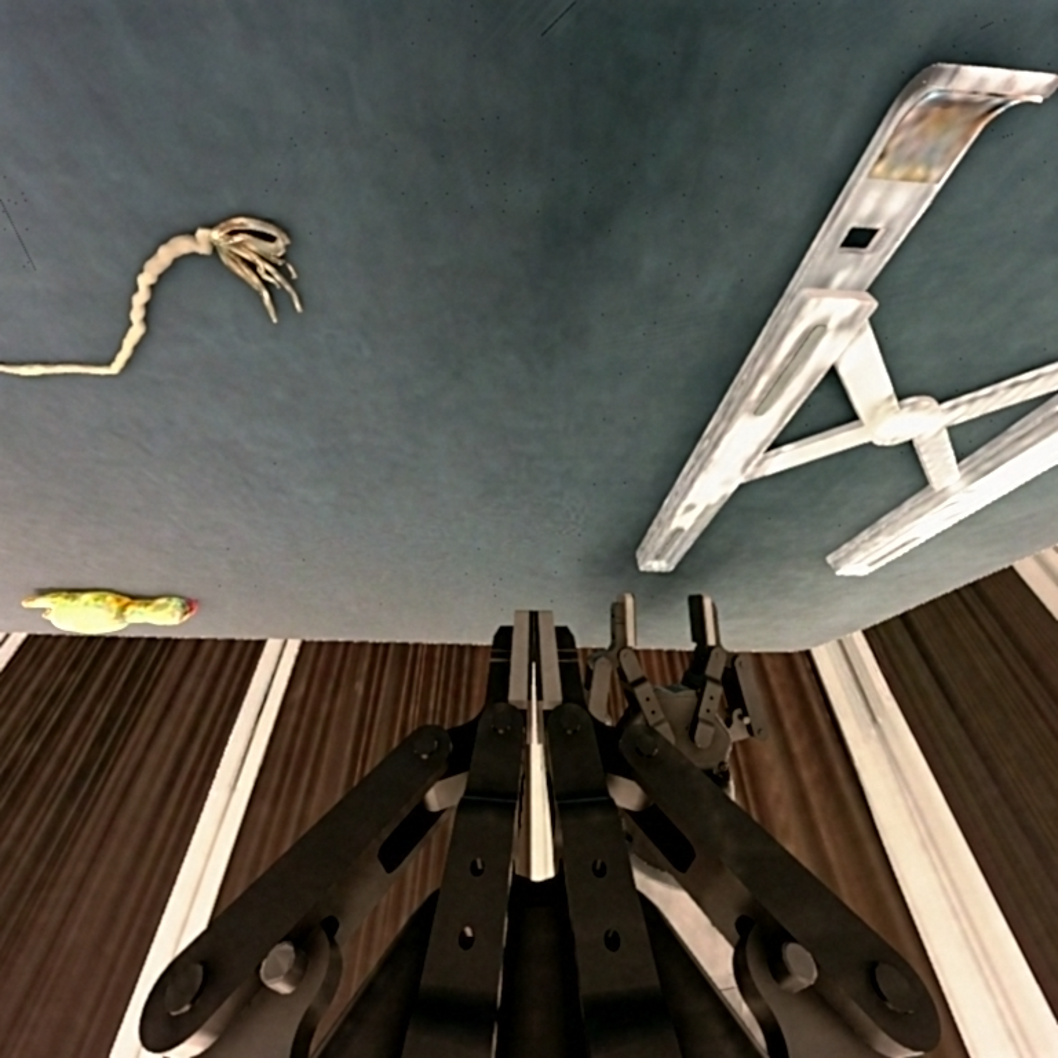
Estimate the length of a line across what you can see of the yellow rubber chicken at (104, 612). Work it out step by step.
Real size ≈ 14.8 cm
Endpoints: (44, 612), (194, 612)
Apparent size = 194 − 44 = 150 px
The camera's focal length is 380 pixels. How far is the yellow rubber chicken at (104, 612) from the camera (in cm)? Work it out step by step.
Distance = focal length × real size / apparent size = 380 × 14.8 / 150 = 37.5 cm
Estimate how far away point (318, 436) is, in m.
0.218
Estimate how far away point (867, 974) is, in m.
0.062
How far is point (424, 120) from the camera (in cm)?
11.5
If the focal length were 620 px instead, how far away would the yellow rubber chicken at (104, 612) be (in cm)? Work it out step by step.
Distance = focal length × real size / apparent size = 620 × 14.8 / 150 = 61.2 cm
